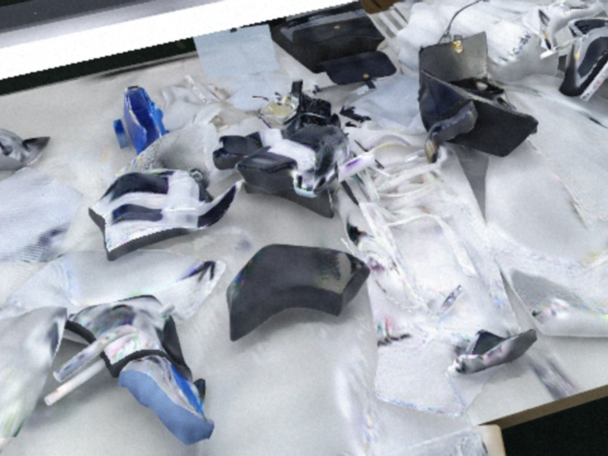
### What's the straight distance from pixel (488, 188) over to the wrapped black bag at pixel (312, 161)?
45 cm

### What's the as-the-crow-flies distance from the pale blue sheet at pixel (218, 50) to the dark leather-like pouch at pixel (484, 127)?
84 cm

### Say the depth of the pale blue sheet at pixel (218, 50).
442 cm

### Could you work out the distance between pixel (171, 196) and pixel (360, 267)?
55 cm

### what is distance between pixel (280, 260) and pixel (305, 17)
112 cm

